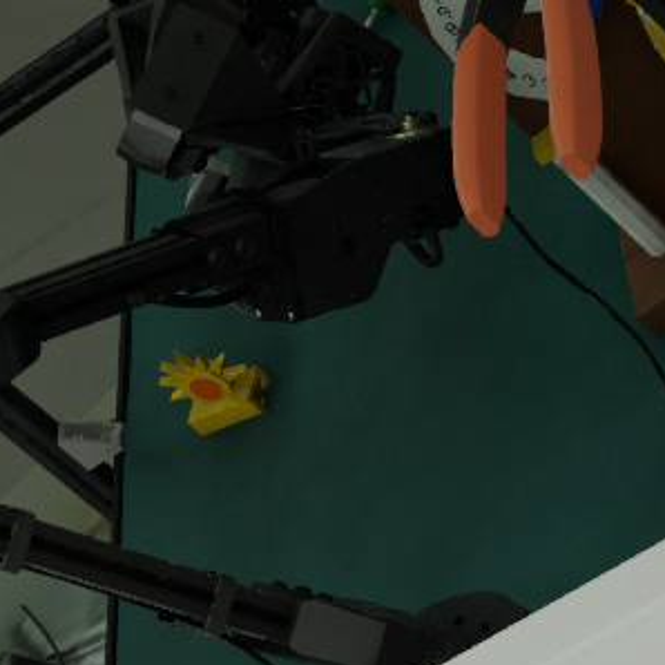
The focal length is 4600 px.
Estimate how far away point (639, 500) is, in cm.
238.5
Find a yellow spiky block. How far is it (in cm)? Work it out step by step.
Location: (224, 387)
Edge pixels: (158, 383), (263, 404)
Apparent size = √((263 − 158)² + (404 − 383)²) = 107 px
Real size ≈ 6.3 cm
Distance = focal length × real size / apparent size = 4600 × 6.3 / 107 = 270.8 cm
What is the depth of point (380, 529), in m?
2.534
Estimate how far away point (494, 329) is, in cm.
256.9
